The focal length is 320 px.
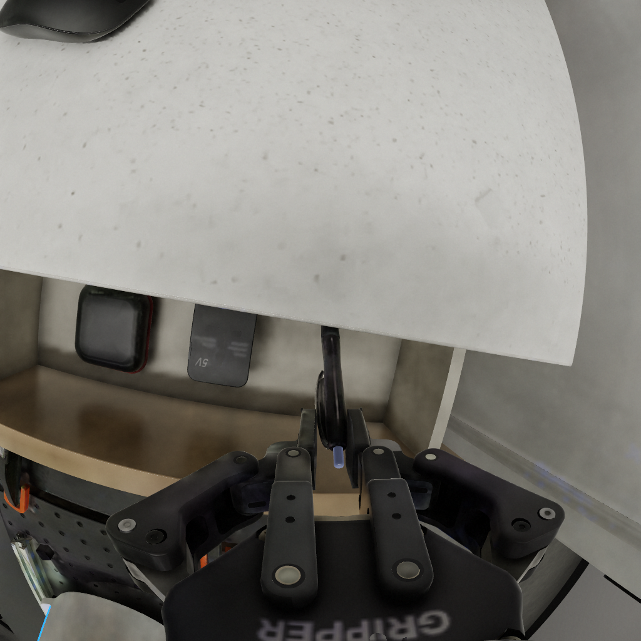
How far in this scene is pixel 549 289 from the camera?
14.3 centimetres

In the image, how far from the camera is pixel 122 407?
0.685 feet

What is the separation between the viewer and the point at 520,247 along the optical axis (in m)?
0.136

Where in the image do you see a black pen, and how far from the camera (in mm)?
(327,393), 159 mm

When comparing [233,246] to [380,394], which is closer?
[233,246]

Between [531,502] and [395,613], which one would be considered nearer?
[395,613]

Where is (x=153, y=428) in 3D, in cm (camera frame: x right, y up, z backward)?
(-11.9, -7.7, -19.4)

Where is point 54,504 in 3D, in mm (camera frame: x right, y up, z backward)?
(-240, -166, -176)

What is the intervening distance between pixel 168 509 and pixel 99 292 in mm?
207

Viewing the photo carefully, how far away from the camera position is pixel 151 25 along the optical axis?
86 mm

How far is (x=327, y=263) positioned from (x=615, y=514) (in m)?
0.276

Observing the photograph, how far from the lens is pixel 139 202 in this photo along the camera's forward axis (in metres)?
0.098

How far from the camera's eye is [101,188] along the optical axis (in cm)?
9.4

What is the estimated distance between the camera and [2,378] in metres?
0.168

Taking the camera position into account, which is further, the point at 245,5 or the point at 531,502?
the point at 245,5

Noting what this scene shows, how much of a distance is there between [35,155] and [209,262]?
0.333 feet

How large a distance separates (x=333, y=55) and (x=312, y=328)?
0.707 feet

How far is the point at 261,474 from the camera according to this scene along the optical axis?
0.100 m
